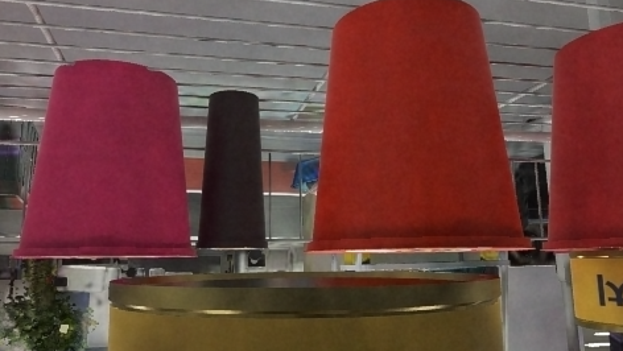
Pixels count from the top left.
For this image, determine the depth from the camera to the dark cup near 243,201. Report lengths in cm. ~33.8 cm.
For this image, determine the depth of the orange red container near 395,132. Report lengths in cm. ~21.5 cm.
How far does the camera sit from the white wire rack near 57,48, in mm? ~281 mm.
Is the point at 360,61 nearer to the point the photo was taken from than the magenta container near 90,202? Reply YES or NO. YES.
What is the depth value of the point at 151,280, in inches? ~4.3 in.
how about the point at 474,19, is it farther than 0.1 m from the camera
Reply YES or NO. YES.
